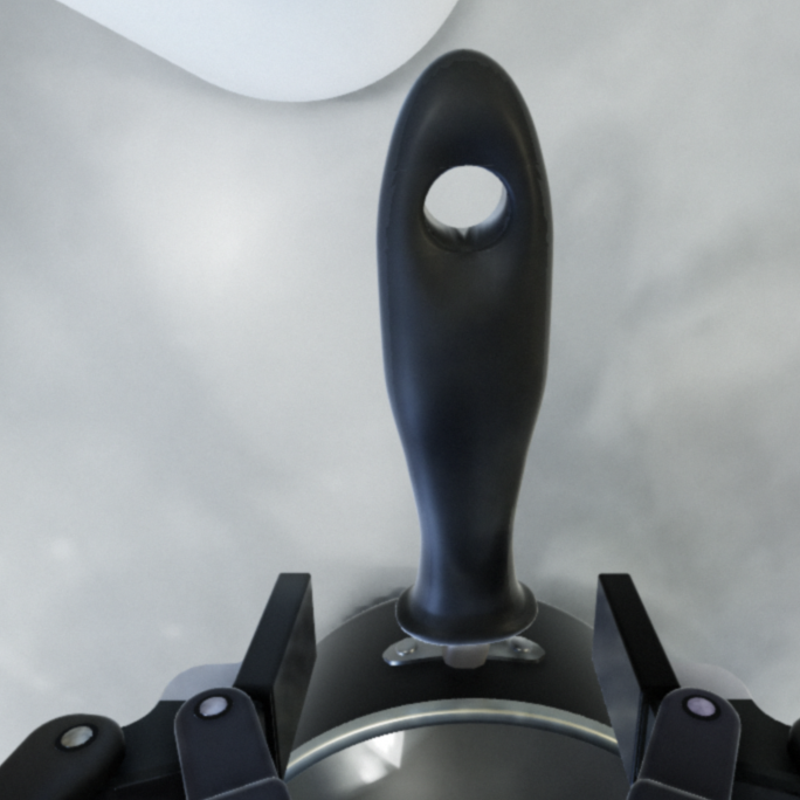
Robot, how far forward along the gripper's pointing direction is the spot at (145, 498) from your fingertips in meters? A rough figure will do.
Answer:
0.11 meters along the approach axis.
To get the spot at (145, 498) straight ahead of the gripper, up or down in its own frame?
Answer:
In the gripper's own frame, the vertical direction toward the spot at (145, 498) is down.
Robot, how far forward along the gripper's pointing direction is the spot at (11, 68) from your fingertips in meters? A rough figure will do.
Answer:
0.11 meters along the approach axis.
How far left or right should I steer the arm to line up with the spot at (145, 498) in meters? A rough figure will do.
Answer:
From here, 0.11 meters to the left.
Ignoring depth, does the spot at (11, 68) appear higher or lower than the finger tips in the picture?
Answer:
In the picture, the spot at (11, 68) appears higher than the finger tips.
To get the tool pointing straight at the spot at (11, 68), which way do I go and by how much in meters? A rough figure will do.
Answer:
0.14 meters to the left and 0.12 meters up, then it's aligned.
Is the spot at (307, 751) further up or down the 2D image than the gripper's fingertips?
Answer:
In the 2D image, the spot at (307, 751) appears further down.
